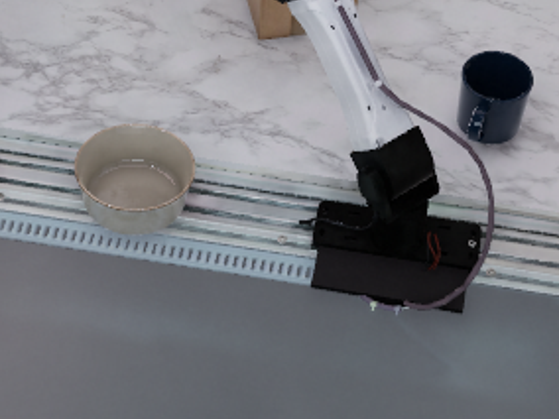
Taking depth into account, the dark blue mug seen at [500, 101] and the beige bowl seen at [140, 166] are forty-five centimetres apart.
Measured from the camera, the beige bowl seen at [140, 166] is two hundred thirty-two centimetres away.
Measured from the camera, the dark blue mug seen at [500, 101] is two hundred thirty-one centimetres away.
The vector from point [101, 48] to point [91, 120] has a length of thirteen centimetres.
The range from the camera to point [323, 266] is two hundred twenty-three centimetres.
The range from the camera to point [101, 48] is two hundred forty-six centimetres.
